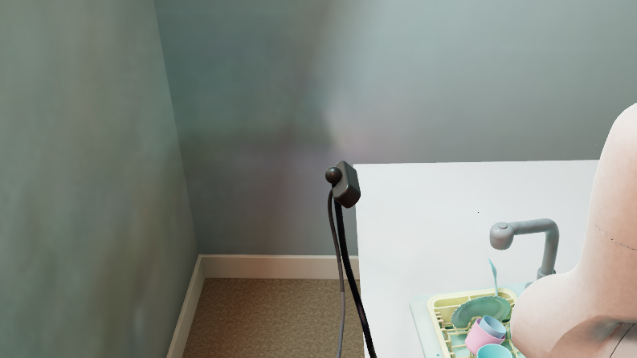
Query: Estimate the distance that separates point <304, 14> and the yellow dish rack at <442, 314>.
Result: 111 cm
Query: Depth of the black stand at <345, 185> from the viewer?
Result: 100 cm
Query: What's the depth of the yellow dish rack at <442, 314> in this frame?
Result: 126 cm
